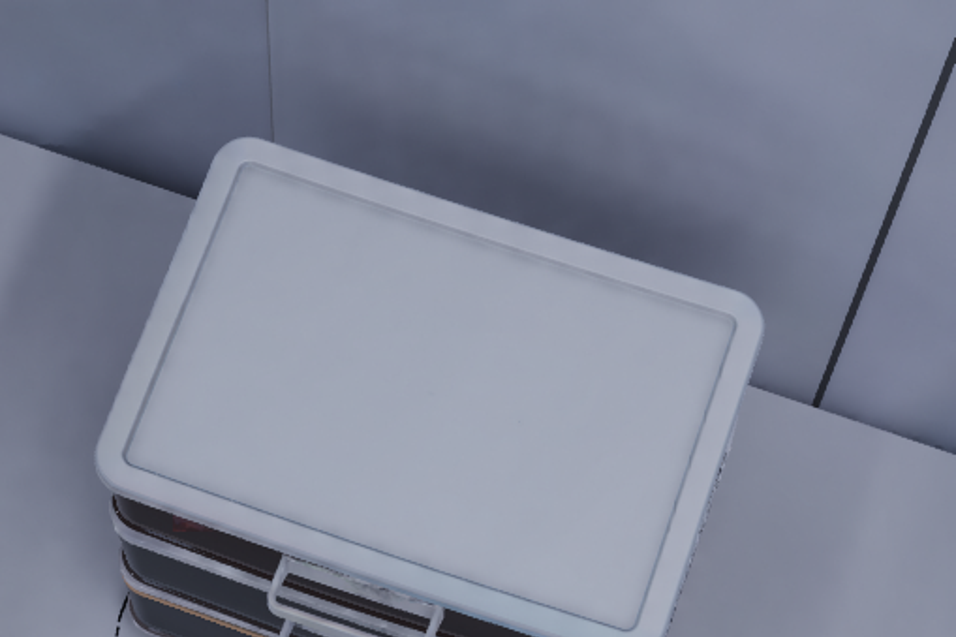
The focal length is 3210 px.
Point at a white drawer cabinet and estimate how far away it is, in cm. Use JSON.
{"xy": [357, 497], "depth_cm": 184.6}
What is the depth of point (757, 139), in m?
1.875
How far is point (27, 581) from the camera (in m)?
2.133
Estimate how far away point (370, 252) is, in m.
1.899
